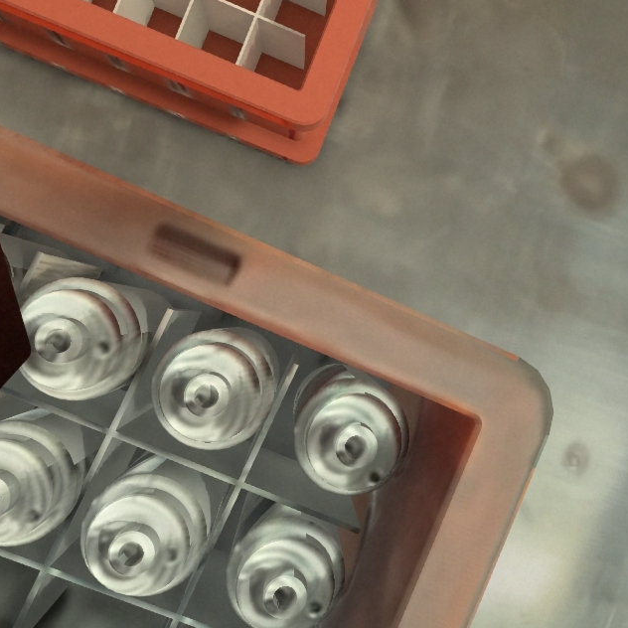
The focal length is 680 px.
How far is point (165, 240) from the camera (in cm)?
16.8
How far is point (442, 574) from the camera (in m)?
0.177
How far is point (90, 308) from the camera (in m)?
0.207
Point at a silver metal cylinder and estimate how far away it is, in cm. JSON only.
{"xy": [210, 389], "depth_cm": 20.9}
